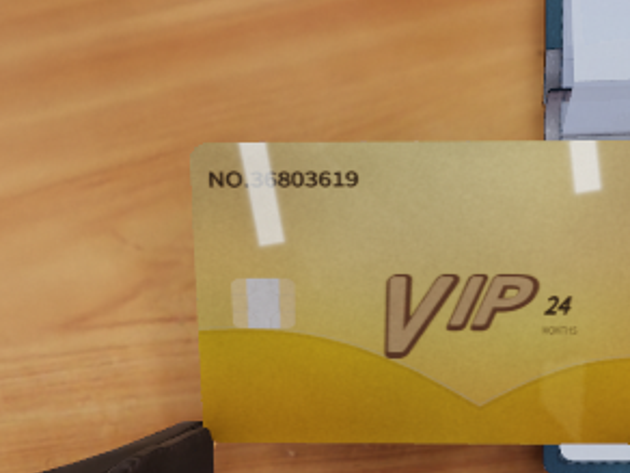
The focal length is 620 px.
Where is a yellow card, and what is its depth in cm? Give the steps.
Pixel: (574, 309)
Edges: (439, 140), (439, 442)
Apparent size = 442 - 140 = 302 px
Real size: about 5.4 cm
Depth = focal length * real size / apparent size = 620 * 5.4 / 302 = 11.1 cm
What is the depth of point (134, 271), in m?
0.156
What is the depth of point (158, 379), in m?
0.159
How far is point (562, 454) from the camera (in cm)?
15.2
